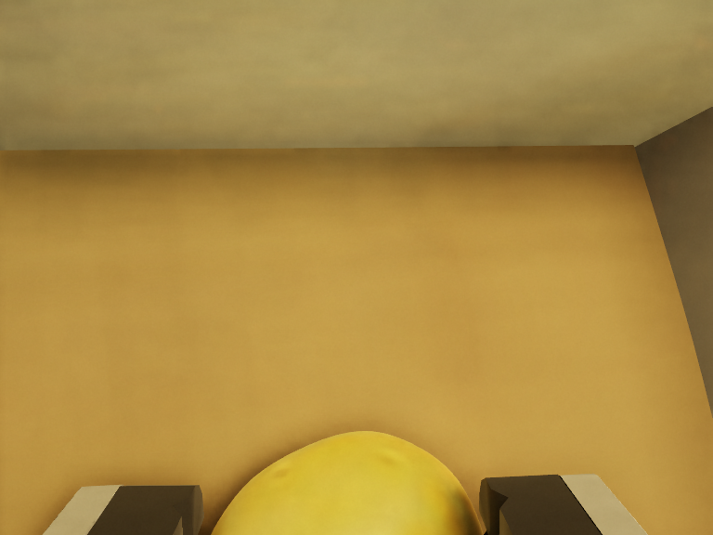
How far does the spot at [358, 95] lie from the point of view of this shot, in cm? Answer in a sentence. The range from the camera to the spot at [358, 95] is 11 cm.
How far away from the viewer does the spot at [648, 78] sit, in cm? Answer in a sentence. From the viewpoint of this photo, the spot at [648, 78] is 11 cm away.
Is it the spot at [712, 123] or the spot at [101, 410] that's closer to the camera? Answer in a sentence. Between the spot at [101, 410] and the spot at [712, 123], the nearer to the camera turns out to be the spot at [101, 410].
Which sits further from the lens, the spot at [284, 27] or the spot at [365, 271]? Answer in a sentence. In this photo, of the spot at [365, 271] and the spot at [284, 27], the more distant one is the spot at [365, 271].
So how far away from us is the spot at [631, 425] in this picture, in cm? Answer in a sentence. Along the camera's viewing axis, the spot at [631, 425] is 13 cm out.
